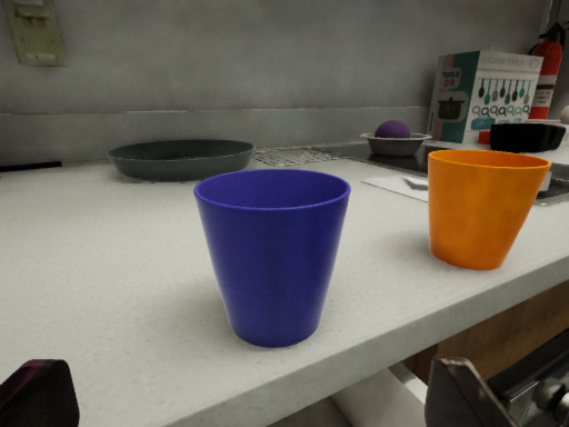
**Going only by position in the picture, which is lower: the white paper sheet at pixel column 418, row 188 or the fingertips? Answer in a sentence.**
The fingertips are lower in the picture.

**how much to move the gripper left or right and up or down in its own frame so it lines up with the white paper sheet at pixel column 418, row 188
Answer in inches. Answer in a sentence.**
To center the white paper sheet at pixel column 418, row 188 on the tool axis, the gripper moves 7.6 inches right and 1.2 inches down.

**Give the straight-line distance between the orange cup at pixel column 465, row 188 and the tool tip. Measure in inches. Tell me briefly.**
7.2 inches away.

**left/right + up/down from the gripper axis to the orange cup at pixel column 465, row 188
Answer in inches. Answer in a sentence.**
The gripper should go 5.0 inches right and 0.7 inches up.

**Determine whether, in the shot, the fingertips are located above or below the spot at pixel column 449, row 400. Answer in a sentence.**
The fingertips appear above the spot at pixel column 449, row 400 in the shot.

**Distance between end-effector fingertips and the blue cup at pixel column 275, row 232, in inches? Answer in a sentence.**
It measures 1.9 inches.

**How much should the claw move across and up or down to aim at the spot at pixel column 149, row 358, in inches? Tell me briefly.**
2.3 inches left and 1.9 inches down, roughly.

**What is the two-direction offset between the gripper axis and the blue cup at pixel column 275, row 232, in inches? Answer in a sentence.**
It's 0.2 inches right and 0.8 inches up.

